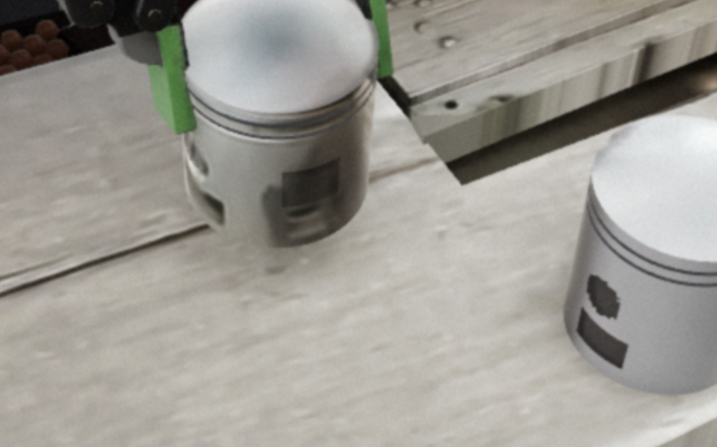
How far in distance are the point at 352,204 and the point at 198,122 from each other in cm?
6.8

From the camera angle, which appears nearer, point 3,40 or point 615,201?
point 615,201

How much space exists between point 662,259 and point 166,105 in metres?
0.170

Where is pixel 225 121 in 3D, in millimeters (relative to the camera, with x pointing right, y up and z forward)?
(-43, 33, 453)

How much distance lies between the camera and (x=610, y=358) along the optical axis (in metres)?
0.515

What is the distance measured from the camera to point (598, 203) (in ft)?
1.563

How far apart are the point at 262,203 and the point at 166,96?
0.049 metres

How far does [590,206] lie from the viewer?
0.485 m

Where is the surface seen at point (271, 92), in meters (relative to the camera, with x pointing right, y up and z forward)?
(-0.028, 0.042, 0.447)

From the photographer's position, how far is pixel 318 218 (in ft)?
1.609

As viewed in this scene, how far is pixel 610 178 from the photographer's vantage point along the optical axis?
1.576 ft

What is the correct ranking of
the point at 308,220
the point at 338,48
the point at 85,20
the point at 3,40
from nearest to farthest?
the point at 85,20
the point at 338,48
the point at 308,220
the point at 3,40

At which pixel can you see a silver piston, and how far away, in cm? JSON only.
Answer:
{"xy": [257, 167], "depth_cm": 46.5}

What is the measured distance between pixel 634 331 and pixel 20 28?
2.466ft

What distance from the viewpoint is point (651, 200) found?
0.471 meters

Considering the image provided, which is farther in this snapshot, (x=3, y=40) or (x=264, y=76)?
(x=3, y=40)

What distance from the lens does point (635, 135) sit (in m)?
0.494

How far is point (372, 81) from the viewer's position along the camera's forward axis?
0.466m
